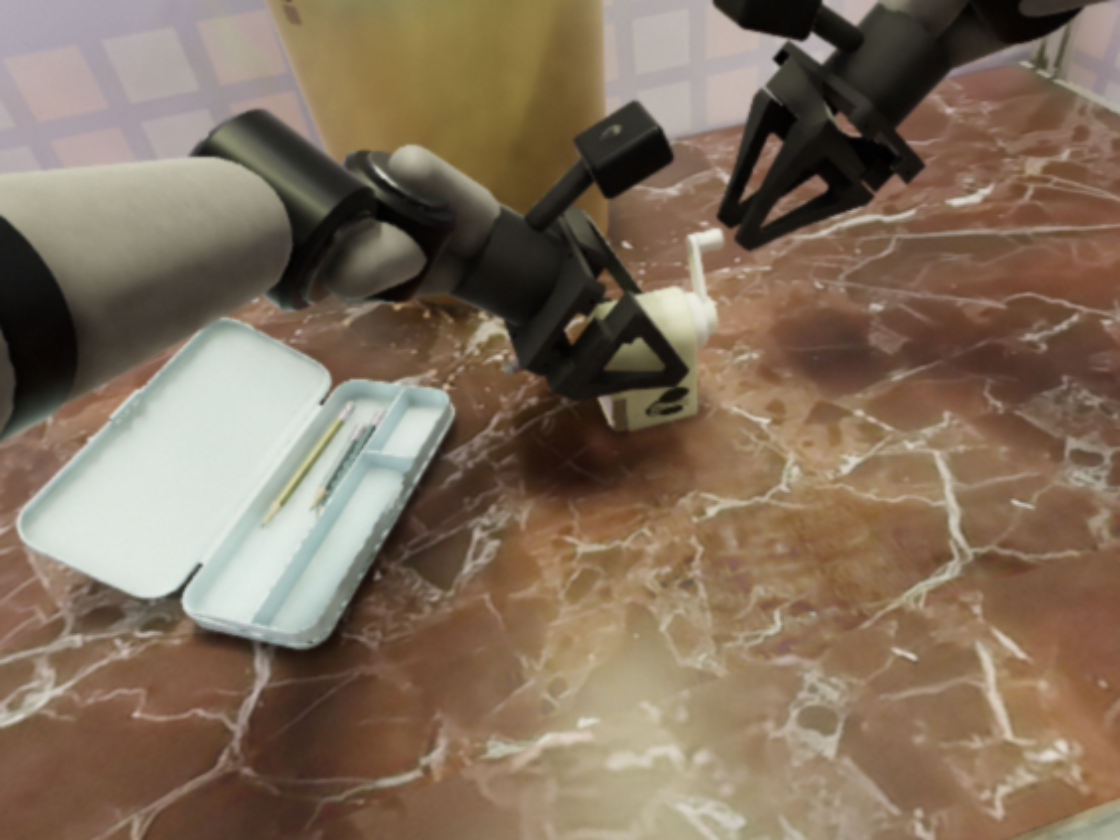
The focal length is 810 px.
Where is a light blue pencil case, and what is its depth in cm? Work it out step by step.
Pixel: (189, 427)
Opposite edges: (111, 415), (386, 537)
Size in pixels = sqrt((386 - 111)**2 + (537 - 415)**2) = 301 px
Actual size ~ 18.7 cm
Distance = focal length * actual size / size in pixels = 810 * 18.7 / 301 = 50.3 cm
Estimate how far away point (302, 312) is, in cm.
67.6
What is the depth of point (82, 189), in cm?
22.1
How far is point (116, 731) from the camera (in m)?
0.417
